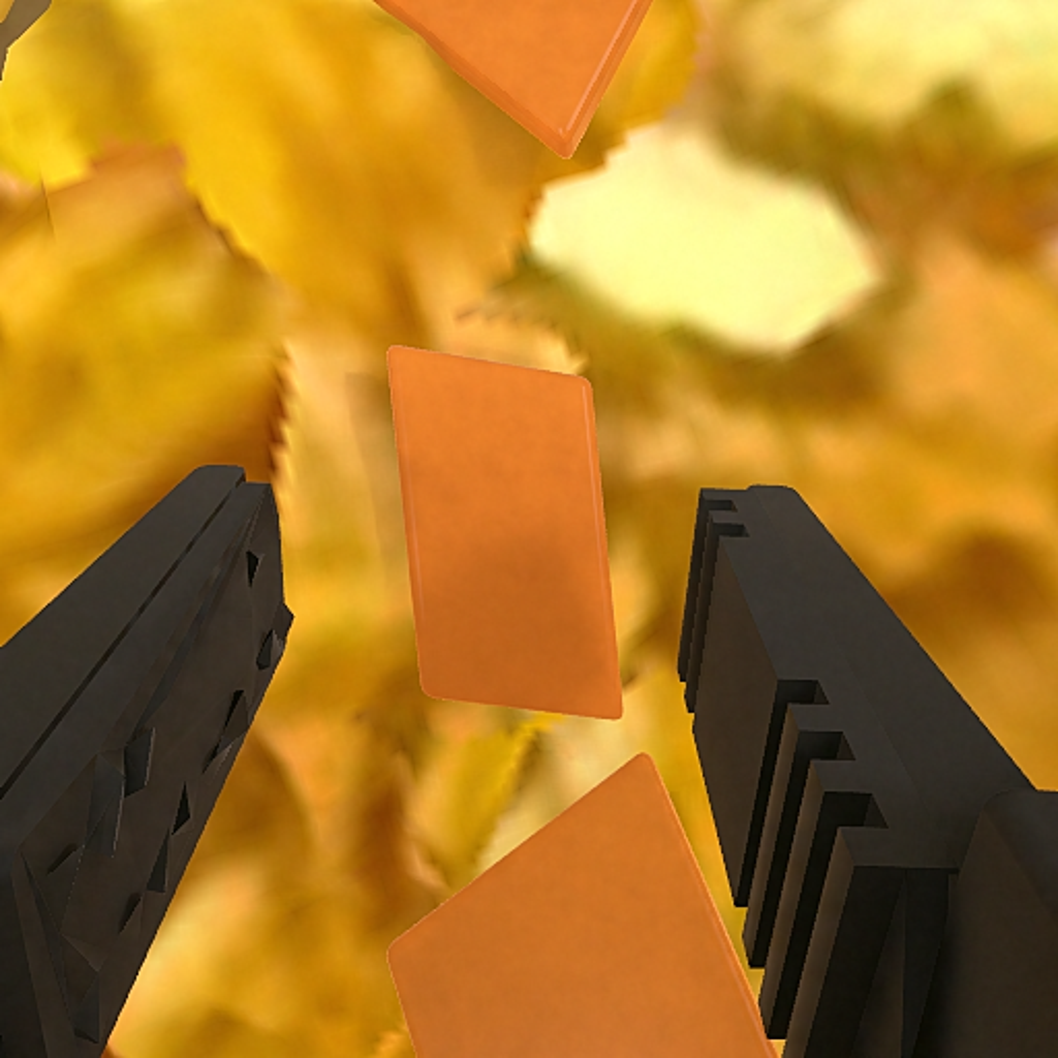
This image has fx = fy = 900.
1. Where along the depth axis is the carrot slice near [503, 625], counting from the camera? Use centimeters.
Somewhere near 8.7 centimeters.
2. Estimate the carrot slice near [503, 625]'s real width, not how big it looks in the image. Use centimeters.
About 1.9 centimeters.
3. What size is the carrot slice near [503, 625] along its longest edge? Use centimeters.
About 3.4 centimeters.
